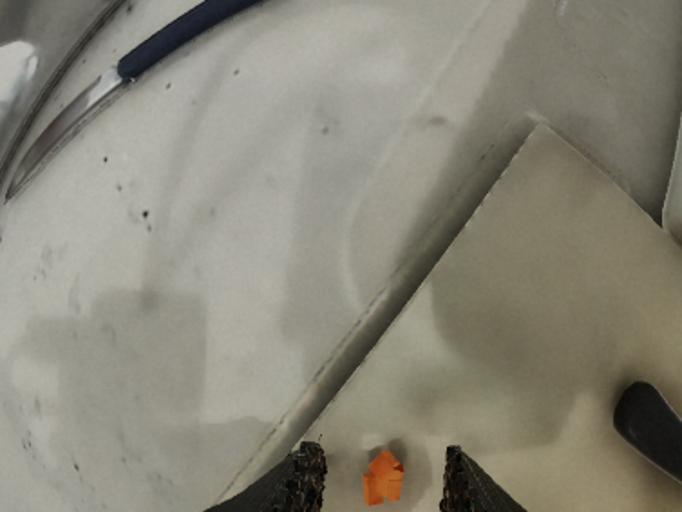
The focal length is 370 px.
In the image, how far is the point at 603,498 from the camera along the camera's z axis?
0.080 metres

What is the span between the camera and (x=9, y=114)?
0.131 meters

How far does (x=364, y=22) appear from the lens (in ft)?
0.417

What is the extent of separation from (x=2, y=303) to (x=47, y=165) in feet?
0.251

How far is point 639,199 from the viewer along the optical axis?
0.103 metres

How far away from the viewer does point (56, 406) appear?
0.127 metres

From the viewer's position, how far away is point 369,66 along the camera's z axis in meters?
0.124

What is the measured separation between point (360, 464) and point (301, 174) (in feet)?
0.304

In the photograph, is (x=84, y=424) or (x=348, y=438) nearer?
(x=348, y=438)

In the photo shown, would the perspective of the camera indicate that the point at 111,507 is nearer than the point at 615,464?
No

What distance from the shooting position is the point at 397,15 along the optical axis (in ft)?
0.413

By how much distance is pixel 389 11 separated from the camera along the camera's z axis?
0.415ft

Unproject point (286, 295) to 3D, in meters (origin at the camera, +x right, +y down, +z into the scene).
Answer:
(-0.017, 0.013, 0.117)

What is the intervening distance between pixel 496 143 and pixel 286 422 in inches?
4.60

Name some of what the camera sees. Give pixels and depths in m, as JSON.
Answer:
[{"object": "black handled kitchen knife", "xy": [650, 418], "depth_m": 0.070}, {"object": "loose carrot cubes", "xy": [382, 480], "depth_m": 0.087}]

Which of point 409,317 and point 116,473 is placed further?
point 116,473

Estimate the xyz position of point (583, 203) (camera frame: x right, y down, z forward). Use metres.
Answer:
(0.073, -0.017, 0.094)

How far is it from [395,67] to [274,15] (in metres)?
0.061
